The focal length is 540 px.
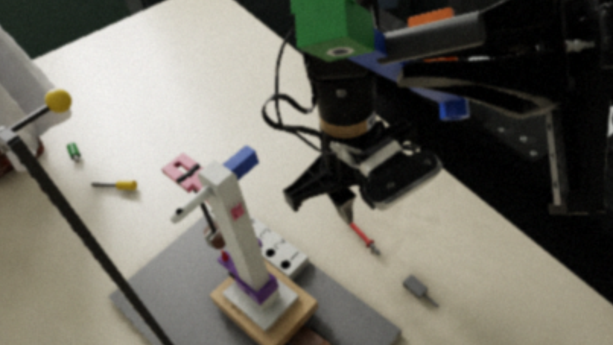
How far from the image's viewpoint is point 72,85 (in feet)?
3.159

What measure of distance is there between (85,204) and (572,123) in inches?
26.78

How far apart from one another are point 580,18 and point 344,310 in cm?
42.9

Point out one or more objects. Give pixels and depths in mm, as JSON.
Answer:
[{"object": "grey board", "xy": [177, 319], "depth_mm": 623}, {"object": "blue bar", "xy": [384, 58], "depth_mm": 245}, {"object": "collar", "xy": [225, 259], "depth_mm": 594}, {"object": "grey block", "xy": [409, 283], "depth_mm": 618}, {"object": "blue block", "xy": [236, 161], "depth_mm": 444}]

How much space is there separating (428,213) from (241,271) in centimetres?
27.2

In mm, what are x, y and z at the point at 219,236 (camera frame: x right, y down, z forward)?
(-89, 66, 553)

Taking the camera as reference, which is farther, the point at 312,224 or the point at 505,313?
the point at 312,224

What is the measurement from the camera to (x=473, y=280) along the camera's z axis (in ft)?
2.038

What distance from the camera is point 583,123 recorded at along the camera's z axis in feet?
0.843

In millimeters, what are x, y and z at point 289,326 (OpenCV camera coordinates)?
(-18, 163, 571)

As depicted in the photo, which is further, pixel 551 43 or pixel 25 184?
pixel 25 184

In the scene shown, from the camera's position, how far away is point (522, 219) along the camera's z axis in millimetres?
795

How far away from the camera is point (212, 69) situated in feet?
3.105

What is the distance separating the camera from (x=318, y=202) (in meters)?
0.723

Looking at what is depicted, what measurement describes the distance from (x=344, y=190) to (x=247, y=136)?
0.291m

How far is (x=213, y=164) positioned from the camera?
440 millimetres

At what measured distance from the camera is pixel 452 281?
24.54 inches

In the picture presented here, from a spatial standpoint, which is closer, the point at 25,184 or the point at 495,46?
the point at 495,46
